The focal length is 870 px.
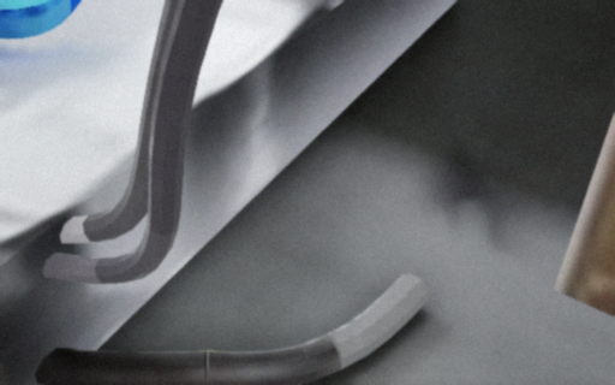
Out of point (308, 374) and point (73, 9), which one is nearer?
point (308, 374)

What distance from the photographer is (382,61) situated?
13.57 inches

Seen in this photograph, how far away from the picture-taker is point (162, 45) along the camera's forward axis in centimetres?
15.5

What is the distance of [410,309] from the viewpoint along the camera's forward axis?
0.834 feet

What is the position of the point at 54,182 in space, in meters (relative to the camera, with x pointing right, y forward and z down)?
(-0.065, 0.225, -0.003)

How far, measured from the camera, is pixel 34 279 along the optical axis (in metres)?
0.216

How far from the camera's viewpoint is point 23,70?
0.262 meters

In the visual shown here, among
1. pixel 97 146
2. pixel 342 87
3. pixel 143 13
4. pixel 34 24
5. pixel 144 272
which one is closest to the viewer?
pixel 144 272

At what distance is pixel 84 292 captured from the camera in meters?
0.237

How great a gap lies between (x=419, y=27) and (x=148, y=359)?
0.193m

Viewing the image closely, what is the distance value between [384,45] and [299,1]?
0.057m

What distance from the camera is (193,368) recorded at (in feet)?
0.765

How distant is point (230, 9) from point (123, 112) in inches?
2.48

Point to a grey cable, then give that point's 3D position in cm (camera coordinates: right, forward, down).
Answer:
[178,65], at (-2.2, 14.7, -2.1)

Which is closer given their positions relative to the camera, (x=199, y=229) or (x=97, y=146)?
(x=97, y=146)

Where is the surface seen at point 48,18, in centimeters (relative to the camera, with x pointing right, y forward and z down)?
(-7.9, 26.6, -5.3)

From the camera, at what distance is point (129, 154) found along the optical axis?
23.3 centimetres

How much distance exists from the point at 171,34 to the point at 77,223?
84 mm
